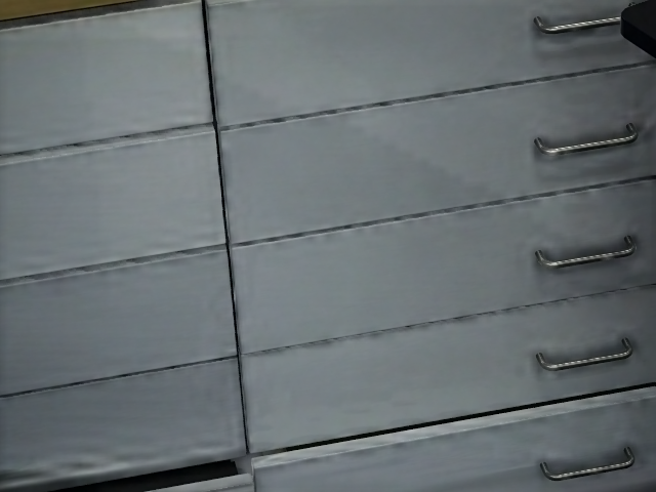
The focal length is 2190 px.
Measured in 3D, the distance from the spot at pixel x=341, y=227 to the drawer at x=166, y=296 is 0.7 feet.
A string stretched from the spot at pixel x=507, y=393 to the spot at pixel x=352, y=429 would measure 0.6 feet.
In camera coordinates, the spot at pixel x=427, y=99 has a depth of 7.4 feet.
